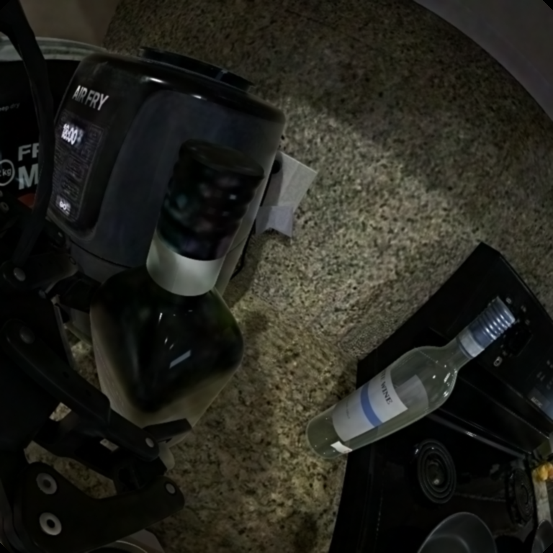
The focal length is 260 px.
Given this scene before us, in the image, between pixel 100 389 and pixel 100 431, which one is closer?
pixel 100 431

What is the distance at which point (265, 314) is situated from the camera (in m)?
0.491

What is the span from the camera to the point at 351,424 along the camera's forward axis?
26.9 cm

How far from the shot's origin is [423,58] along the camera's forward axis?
236 mm

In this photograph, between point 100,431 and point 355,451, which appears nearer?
point 100,431

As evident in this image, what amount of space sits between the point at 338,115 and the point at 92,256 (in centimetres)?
34.6

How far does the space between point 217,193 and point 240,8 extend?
42.9 centimetres

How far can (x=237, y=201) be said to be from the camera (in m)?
0.080

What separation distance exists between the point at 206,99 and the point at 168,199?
0.392 feet

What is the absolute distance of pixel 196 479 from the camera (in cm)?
23.1

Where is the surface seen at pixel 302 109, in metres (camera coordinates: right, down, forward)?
(0.037, -0.238, 0.325)

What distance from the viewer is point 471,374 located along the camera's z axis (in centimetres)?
38.1

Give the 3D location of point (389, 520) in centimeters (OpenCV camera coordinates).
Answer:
(15.1, 32.5, 22.1)

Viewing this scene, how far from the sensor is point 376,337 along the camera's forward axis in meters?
0.480

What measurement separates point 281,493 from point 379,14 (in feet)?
2.149

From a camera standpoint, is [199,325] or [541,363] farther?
[541,363]

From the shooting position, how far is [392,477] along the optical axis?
0.278m
